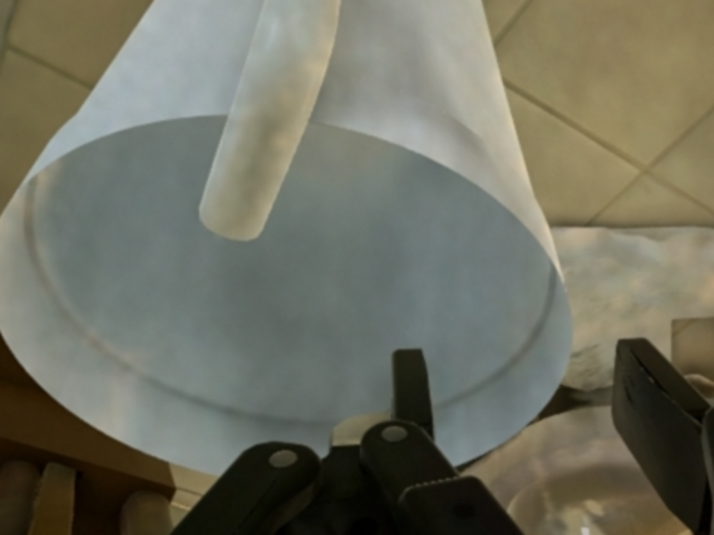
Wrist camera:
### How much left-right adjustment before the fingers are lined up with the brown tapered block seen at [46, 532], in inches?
5.7 inches to the left

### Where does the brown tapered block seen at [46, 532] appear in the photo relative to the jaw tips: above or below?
below

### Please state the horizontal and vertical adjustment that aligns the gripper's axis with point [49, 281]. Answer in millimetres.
123 millimetres to the left, 11 millimetres up

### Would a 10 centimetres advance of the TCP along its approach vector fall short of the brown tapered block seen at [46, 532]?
no

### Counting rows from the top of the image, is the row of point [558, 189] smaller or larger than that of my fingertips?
smaller

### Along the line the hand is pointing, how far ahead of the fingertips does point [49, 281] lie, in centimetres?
around 4.2 centimetres

